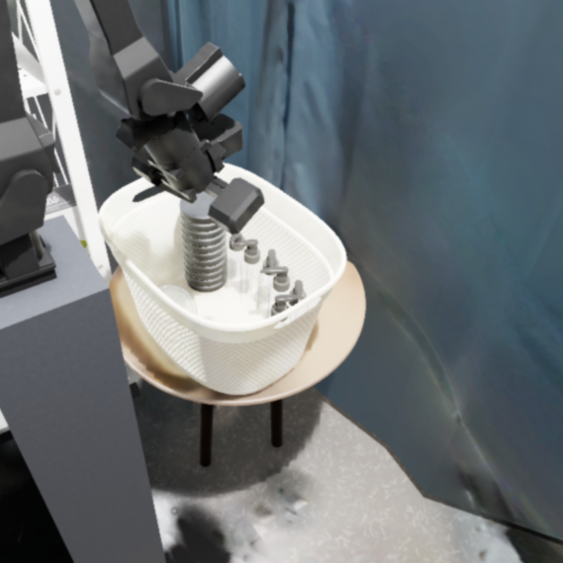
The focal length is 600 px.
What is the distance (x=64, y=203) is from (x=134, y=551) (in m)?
0.631

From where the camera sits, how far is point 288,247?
100.3 centimetres

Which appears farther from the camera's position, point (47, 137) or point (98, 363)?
point (98, 363)

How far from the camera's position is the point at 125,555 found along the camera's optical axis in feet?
3.413

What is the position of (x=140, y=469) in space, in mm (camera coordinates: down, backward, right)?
(276, -892, -208)

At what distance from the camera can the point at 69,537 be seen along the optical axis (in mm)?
900

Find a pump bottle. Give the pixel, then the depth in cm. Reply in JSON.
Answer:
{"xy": [248, 270], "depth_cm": 101.3}

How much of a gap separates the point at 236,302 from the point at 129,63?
580 mm

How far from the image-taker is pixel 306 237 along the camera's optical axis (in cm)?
96.7

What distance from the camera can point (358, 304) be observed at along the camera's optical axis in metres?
1.101

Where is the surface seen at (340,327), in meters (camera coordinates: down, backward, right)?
(0.080, -1.060, 0.104)

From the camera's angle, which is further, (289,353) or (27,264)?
(289,353)

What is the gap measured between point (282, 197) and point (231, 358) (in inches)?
11.20

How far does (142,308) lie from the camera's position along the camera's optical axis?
93.6cm

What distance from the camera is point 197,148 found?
0.691 meters

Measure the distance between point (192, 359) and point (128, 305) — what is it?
0.772ft

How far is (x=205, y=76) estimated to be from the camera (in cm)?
65.3

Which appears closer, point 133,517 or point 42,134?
point 42,134
